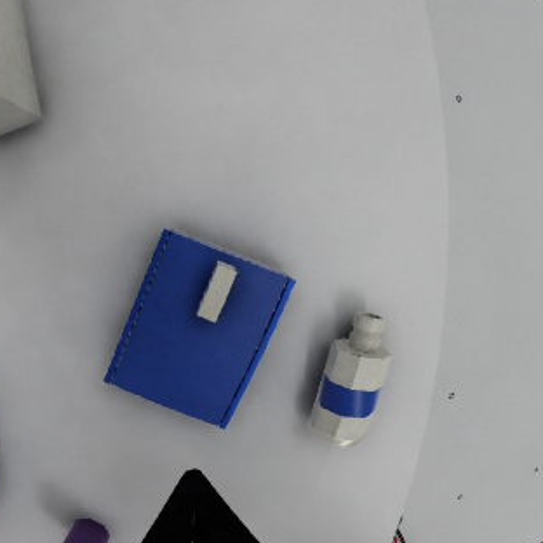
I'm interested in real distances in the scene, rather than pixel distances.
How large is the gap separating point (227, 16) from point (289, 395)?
0.644 ft

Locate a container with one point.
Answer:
(364, 380)

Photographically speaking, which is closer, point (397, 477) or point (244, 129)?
point (244, 129)

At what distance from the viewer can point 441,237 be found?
0.207 m

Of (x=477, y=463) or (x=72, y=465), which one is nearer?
(x=72, y=465)

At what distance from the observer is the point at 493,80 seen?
0.254 metres

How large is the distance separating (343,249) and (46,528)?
0.827 feet

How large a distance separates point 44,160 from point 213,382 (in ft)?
0.443

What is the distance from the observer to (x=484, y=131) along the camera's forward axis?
257 millimetres

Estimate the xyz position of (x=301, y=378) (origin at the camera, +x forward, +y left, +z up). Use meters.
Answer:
(0.207, -0.017, -0.055)

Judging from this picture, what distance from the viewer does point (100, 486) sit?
203 mm

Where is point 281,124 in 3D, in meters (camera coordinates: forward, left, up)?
(0.187, -0.006, 0.070)

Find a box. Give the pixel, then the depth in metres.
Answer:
(204, 354), 0.174 metres

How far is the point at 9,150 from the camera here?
0.169m

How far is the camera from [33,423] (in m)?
0.192

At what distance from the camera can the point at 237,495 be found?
213 millimetres

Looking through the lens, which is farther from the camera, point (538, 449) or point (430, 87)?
point (538, 449)

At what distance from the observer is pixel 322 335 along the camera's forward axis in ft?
0.671

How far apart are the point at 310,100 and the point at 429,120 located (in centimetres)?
6.7
